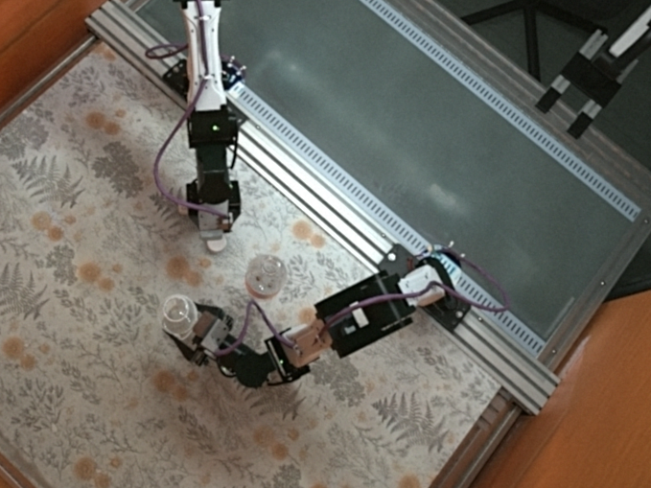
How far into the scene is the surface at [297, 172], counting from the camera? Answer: Roughly 142 centimetres.
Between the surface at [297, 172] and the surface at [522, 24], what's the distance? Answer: Roughly 150 centimetres.
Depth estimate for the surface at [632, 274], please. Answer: Roughly 234 centimetres.
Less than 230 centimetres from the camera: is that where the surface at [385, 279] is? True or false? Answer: True.
